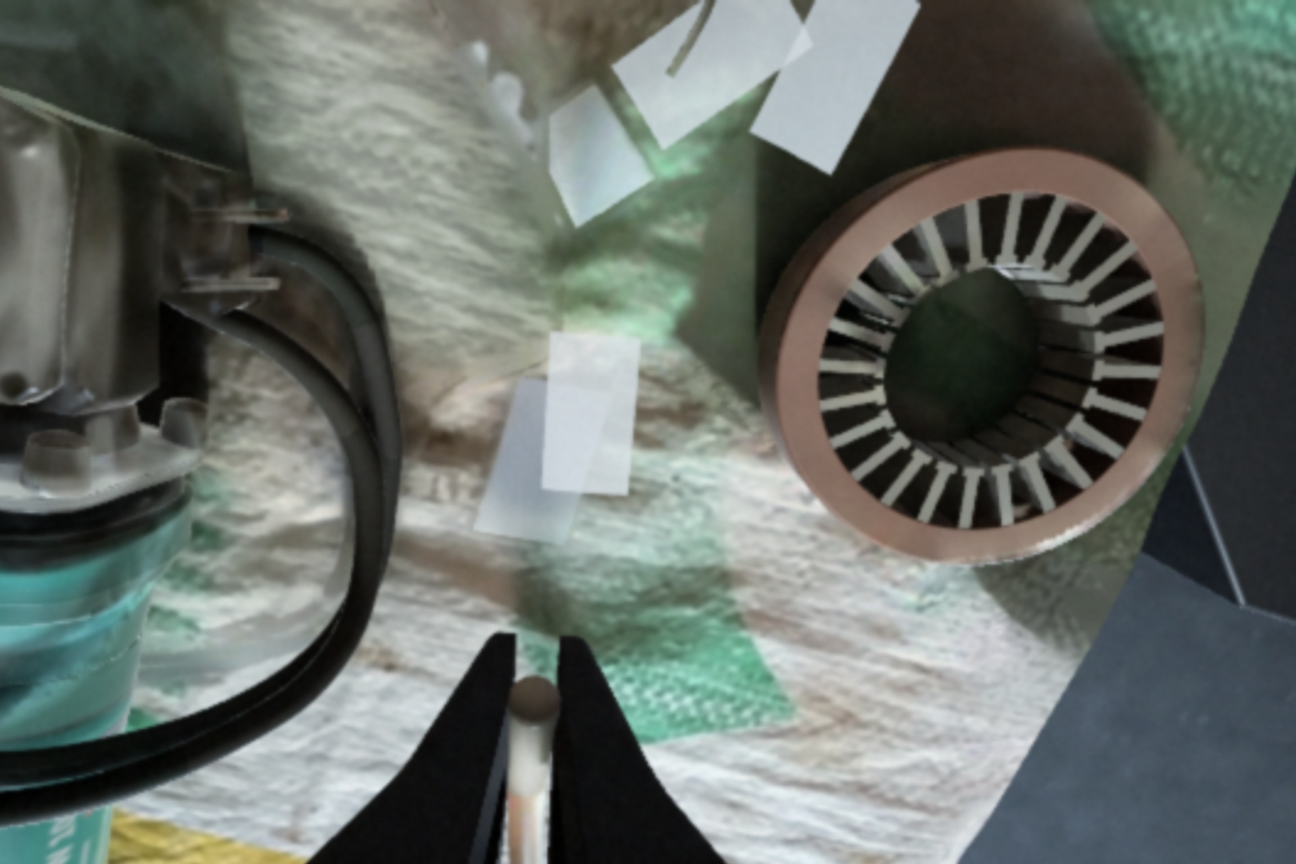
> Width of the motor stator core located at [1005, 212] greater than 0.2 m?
no
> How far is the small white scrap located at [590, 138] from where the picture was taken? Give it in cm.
around 19.2 cm
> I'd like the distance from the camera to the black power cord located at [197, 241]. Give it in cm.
around 18.3 cm
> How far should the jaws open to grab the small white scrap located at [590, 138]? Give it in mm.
around 20 mm
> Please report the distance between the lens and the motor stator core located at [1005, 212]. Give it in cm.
around 17.3 cm
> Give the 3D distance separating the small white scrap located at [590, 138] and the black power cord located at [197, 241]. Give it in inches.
around 3.6 in
